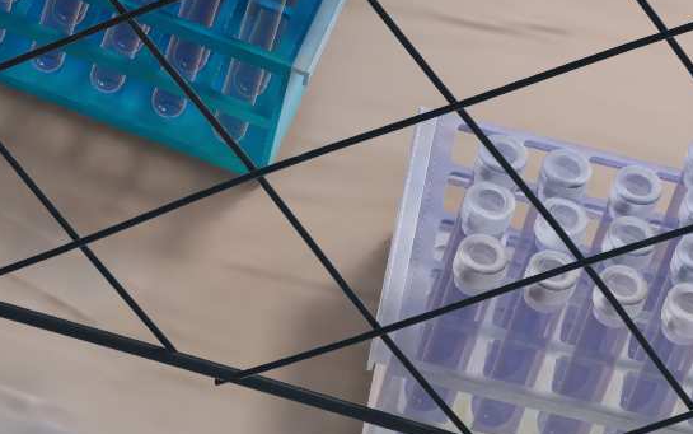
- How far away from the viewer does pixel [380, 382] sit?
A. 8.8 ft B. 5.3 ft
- B
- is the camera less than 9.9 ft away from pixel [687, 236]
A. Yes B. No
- A
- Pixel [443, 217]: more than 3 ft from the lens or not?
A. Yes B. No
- A
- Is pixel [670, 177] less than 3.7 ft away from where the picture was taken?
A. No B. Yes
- A
